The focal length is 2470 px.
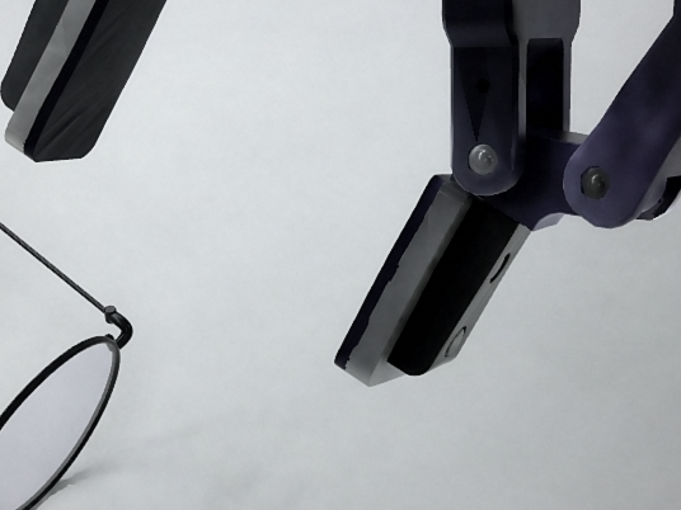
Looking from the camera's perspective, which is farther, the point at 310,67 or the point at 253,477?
the point at 310,67

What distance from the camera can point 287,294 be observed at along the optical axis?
56.5 cm

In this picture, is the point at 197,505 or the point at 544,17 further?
the point at 197,505

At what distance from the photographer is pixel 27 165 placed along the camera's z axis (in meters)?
0.599

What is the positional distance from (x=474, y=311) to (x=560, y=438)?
0.122 m

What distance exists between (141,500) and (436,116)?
0.138 metres

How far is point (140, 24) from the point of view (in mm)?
441

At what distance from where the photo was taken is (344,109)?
61.0 cm

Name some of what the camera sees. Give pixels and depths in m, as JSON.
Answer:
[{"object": "black wire framed glasses", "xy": [10, 483], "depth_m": 0.503}]

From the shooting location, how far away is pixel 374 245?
1.888 ft

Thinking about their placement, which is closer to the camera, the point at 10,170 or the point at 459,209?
the point at 459,209

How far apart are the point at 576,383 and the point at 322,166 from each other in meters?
0.092

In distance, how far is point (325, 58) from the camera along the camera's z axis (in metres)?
0.624

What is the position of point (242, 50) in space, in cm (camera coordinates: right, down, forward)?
(-2.5, -5.2, 62.8)

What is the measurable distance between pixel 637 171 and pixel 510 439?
0.153 m

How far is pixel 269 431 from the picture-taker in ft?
1.755

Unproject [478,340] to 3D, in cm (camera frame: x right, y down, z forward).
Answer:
(3.1, 1.9, 55.2)

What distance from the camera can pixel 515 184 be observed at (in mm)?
402
